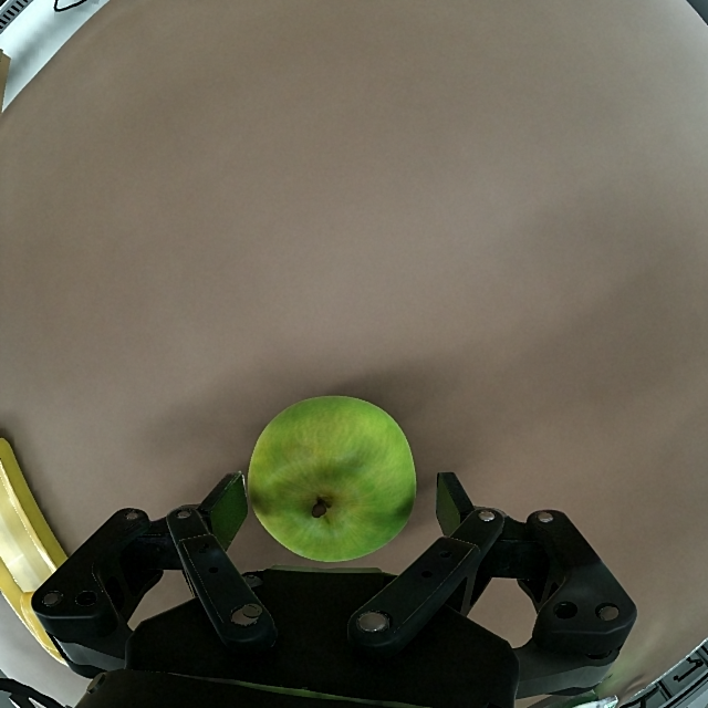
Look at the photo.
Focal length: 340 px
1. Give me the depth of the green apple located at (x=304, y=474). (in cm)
about 13.2 cm
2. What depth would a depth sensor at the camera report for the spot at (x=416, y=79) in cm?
about 17.7 cm
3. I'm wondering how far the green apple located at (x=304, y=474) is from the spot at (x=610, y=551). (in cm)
about 27.1 cm
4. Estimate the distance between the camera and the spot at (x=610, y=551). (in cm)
about 19.9 cm
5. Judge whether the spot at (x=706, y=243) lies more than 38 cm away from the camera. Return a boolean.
false
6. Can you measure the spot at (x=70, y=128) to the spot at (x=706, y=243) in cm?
about 57.0 cm
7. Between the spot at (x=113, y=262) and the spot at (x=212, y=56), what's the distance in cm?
about 17.6 cm
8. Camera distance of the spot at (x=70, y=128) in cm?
about 18.8 cm
